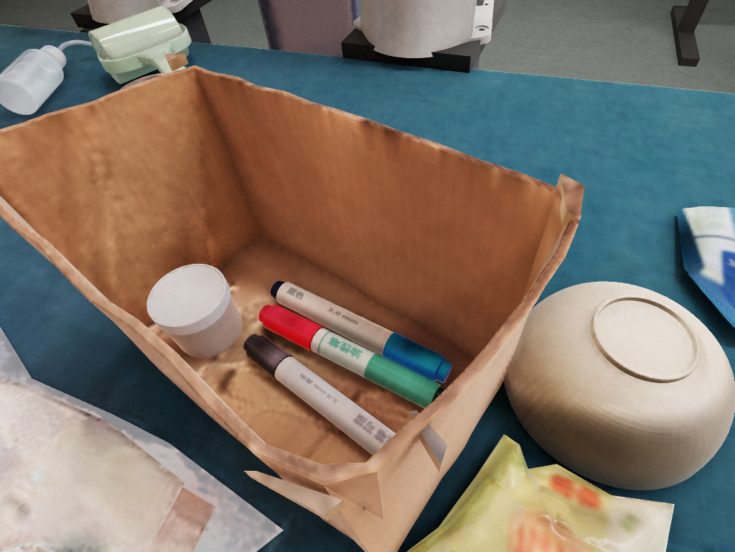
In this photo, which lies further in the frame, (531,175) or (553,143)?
(553,143)

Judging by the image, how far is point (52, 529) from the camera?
0.766 feet

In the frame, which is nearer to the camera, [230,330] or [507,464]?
[507,464]

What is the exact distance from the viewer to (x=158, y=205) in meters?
0.28

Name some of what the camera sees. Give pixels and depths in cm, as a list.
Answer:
- lint roller (115, 49): 53.3 cm
- squeeze bottle (17, 87): 51.1 cm
- white marker (335, 411): 24.7 cm
- white cylinder (205, 346): 28.2 cm

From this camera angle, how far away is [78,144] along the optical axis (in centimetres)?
22.9

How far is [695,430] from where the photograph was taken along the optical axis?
20.3cm

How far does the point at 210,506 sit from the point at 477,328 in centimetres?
17.9

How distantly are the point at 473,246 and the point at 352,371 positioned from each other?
12.2 cm

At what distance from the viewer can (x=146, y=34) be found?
21.58 inches

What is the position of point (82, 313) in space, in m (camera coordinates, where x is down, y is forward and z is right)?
(0.029, 0.334, -0.220)

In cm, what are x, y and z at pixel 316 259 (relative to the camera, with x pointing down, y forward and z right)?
(-1.3, 33.0, -3.9)

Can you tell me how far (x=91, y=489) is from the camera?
24.5 centimetres

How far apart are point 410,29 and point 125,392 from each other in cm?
47.8

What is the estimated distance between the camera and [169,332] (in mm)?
266

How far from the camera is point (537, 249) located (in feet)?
0.59

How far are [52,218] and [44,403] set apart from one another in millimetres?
131

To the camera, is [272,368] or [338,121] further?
[272,368]
